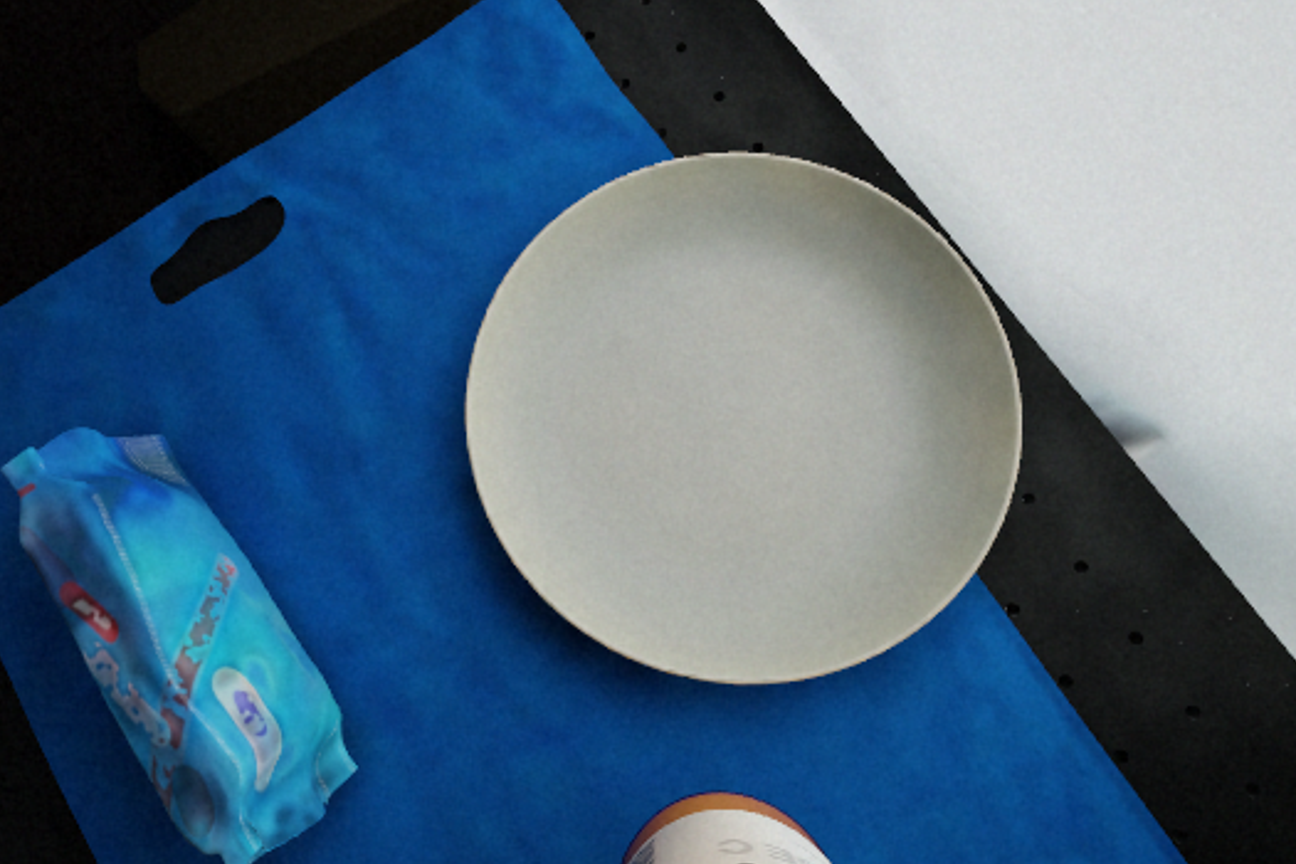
To pick up the blue packet, how wide is it across? (in cm)
7.2 cm
Please work out how wide the plate is. (in cm)
20.3 cm
Estimate the real-world distance between the plate at (682, 445) and the blue packet at (132, 512). (in cm)
20.5 cm
Before I go further, how long is the blue packet? (in cm)
16.8 cm
Checking: how far is the plate from my camera right now? (in cm)
30.2 cm
